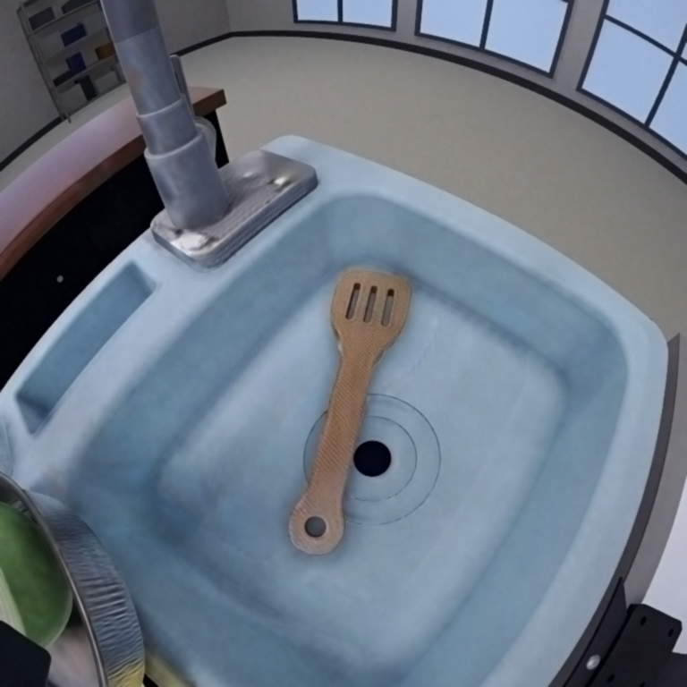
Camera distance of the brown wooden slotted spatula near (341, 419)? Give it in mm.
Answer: 159 mm, roughly.
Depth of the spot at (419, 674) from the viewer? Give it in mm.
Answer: Around 92 mm.
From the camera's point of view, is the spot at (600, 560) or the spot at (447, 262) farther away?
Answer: It's the spot at (447, 262).
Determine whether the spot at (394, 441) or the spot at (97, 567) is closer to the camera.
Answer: Should be the spot at (97, 567).
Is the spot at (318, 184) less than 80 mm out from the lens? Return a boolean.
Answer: false
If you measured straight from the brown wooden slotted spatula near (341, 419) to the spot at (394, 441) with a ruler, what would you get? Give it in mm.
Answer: About 30 mm, straight-line.
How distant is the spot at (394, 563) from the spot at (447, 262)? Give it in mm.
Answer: About 153 mm, straight-line.
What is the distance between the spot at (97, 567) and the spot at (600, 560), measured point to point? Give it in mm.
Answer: Approximately 164 mm.
